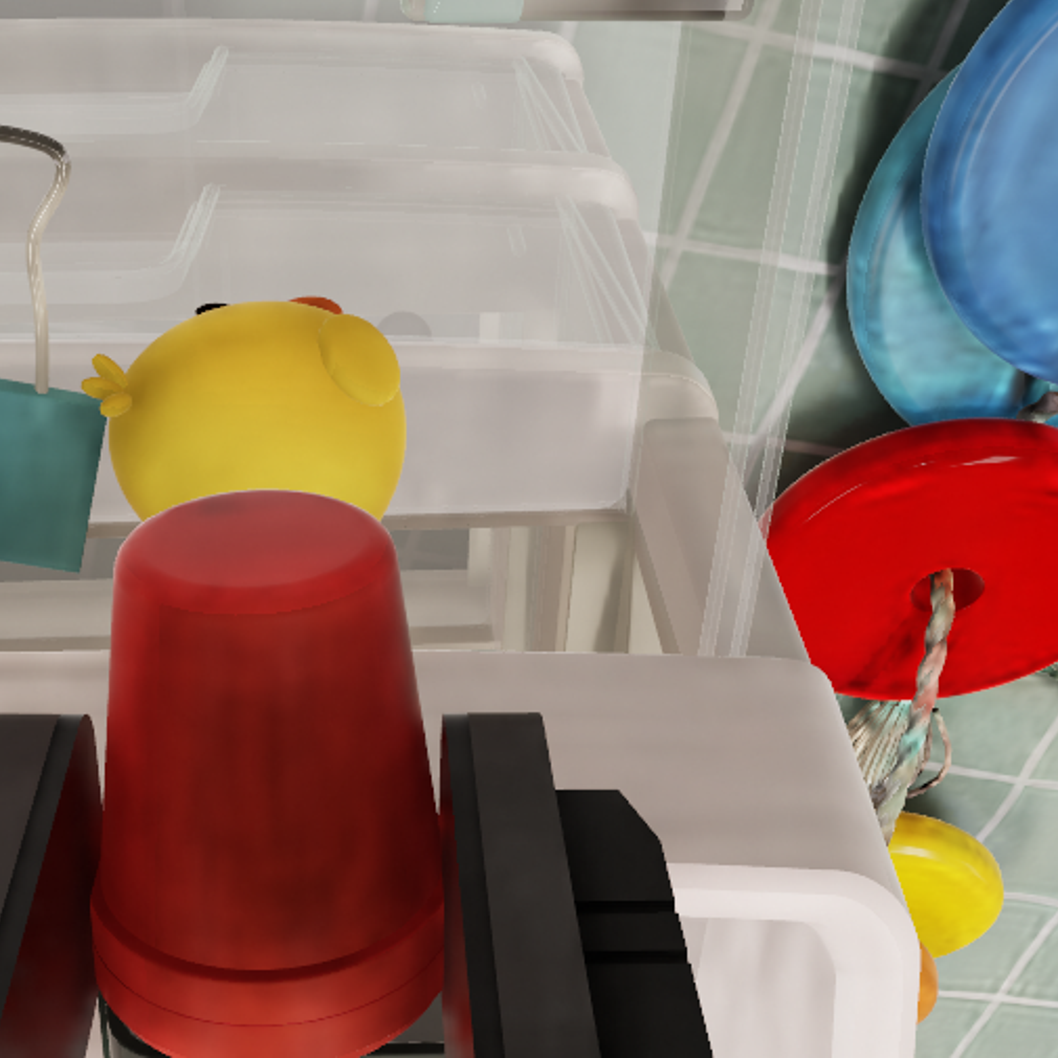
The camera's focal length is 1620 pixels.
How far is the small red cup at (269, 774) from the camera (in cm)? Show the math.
Physical size ≈ 2.2 cm
Endpoints: (104, 774), (431, 774)
Size in the image = 431 − 104 = 327 px
Depth = focal length × physical size ÷ size in the image = 1620 × 2.2 ÷ 327 = 10.9 cm
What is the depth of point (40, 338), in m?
0.199
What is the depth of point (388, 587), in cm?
10.5
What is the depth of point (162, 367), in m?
0.176
